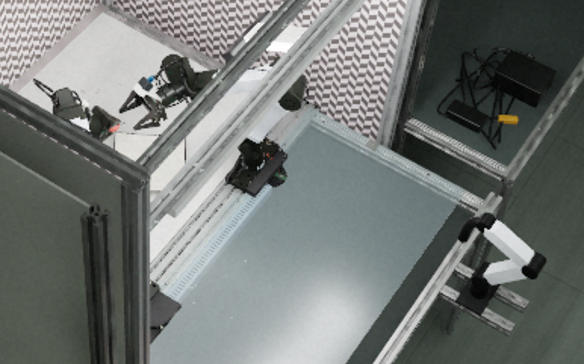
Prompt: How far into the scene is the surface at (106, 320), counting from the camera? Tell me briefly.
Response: Depth: 2.48 m.

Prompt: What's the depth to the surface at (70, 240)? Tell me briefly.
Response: 2.41 m or so.

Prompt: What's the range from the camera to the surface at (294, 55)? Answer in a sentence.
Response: I'd estimate 2.75 m.

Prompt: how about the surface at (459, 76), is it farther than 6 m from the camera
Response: no

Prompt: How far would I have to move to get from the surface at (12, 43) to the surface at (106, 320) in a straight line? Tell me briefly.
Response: Estimated: 1.58 m.

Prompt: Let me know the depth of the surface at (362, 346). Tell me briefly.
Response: About 3.52 m from the camera.

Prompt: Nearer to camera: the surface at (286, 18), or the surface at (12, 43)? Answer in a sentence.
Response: That would be the surface at (286, 18).

